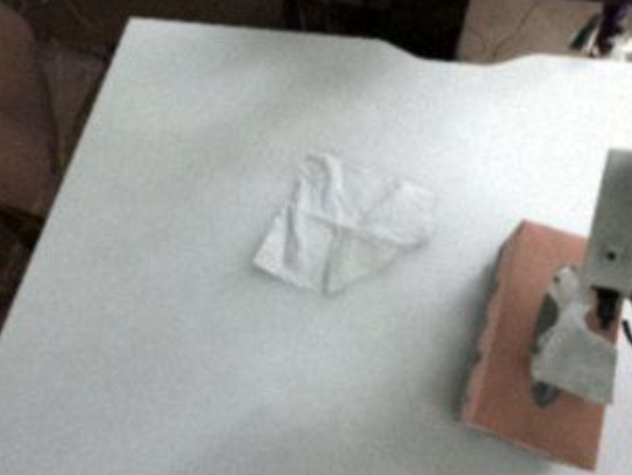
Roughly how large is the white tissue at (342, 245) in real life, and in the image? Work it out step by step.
Real size: about 20.2 cm
Opposite edges: (322, 295), (374, 171)
Size in pixels = sqrt((374 - 322)^2 + (295 - 171)^2) = 134 px
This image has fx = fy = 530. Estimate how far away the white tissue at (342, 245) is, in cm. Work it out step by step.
Distance from the camera = focal length * real size / size in pixels = 530 * 20.2 / 134 = 79.9 cm
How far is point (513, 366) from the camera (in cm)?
56.0
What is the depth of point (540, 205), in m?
0.744
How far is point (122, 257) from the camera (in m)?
0.818
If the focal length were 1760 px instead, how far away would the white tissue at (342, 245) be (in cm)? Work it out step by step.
Distance from the camera = focal length * real size / size in pixels = 1760 * 20.2 / 134 = 265.3 cm
